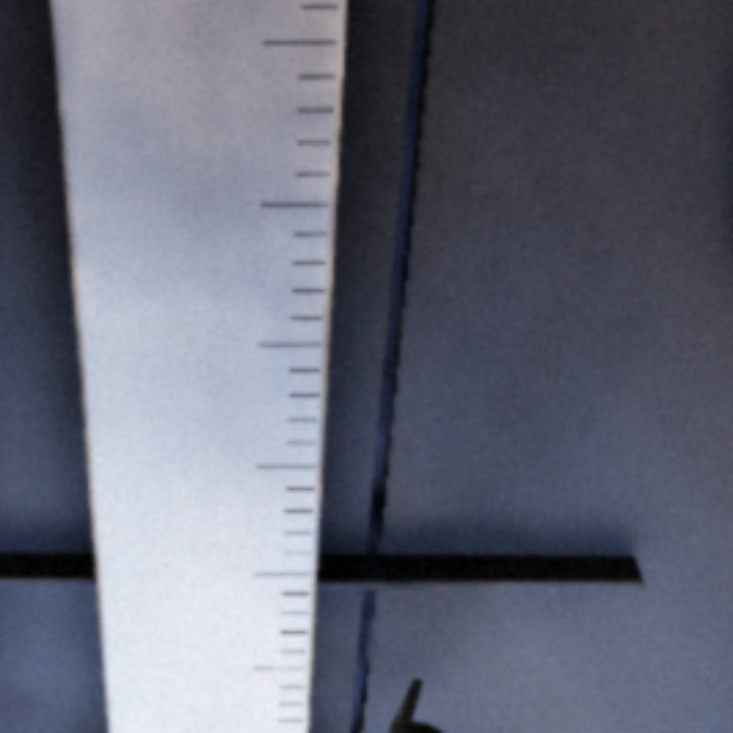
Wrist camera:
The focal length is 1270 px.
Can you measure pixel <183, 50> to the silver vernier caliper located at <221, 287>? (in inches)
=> 0.6 inches
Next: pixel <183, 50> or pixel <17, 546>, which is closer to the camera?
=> Pixel <183, 50>
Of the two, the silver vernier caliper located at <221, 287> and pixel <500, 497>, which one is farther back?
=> Pixel <500, 497>
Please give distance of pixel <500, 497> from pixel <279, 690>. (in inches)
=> 0.9 inches
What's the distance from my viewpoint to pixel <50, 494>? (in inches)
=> 3.7 inches
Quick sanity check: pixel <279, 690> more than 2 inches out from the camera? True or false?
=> True
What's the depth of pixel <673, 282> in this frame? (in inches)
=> 3.4 inches
